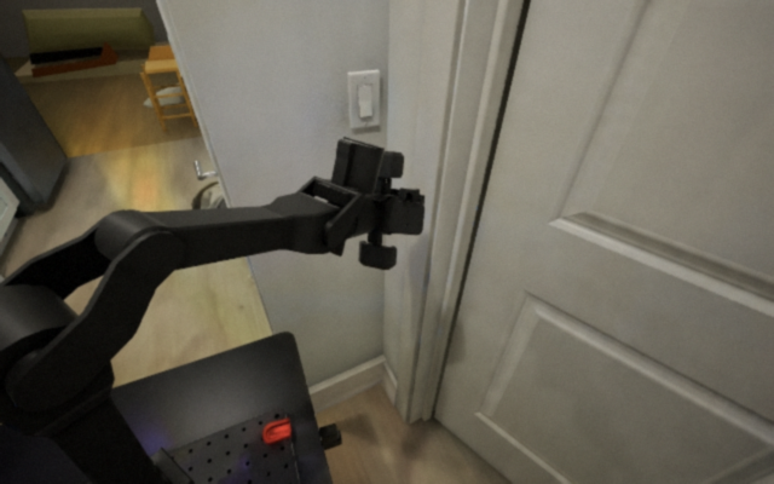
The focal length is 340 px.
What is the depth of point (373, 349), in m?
1.325
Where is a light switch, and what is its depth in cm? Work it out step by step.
Position in the image: (365, 110)
Endpoints: (365, 86), (365, 115)
Size in pixels = 115 − 86 = 29 px
Actual size ≈ 5.8 cm
Depth = focal length × actual size ÷ size in pixels = 340 × 5.8 ÷ 29 = 68.0 cm
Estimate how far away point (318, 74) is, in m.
0.651
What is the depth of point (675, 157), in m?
0.463
